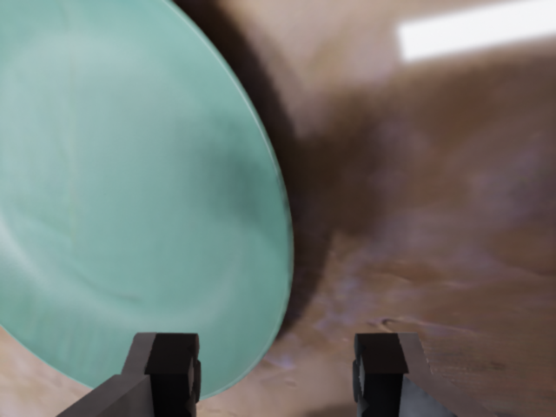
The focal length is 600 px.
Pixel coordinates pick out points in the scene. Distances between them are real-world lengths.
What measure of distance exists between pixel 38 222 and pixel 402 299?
0.16 metres

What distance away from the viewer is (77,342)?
0.857ft

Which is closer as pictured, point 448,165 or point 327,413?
point 448,165

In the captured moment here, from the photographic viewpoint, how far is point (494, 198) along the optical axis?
0.559ft

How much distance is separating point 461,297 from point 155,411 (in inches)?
4.02

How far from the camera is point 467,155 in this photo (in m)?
0.17

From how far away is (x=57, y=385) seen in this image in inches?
12.11

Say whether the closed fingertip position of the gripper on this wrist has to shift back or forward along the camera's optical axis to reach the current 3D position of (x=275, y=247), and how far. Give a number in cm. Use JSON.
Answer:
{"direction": "forward", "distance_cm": 4.1}

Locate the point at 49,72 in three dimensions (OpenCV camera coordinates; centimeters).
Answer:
(-8.3, -4.9, 21.8)

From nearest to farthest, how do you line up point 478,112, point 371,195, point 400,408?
point 400,408
point 478,112
point 371,195

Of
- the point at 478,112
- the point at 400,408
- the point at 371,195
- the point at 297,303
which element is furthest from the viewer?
the point at 297,303

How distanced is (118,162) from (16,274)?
0.284 ft

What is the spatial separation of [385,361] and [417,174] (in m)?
0.07

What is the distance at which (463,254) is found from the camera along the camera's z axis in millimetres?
181

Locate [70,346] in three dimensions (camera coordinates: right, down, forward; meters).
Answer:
(-0.090, 0.060, 0.262)

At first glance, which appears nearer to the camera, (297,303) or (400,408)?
(400,408)

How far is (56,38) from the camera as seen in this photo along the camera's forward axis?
210 millimetres

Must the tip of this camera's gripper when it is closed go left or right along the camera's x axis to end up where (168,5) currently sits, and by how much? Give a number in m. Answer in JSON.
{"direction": "left", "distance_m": 0.030}

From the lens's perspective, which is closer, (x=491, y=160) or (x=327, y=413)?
(x=491, y=160)

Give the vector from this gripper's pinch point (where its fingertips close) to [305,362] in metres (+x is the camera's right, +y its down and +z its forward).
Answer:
(0.011, 0.023, 0.079)

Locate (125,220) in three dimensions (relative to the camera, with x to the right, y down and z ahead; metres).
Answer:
(-0.059, 0.005, 0.232)

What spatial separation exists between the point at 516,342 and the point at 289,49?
0.11 meters

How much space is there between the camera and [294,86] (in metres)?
0.18

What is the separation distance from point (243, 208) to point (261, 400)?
9.0 centimetres

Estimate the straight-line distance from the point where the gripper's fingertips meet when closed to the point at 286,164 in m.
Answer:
0.07

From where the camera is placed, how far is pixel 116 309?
0.25m

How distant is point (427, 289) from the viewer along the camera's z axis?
0.19 meters
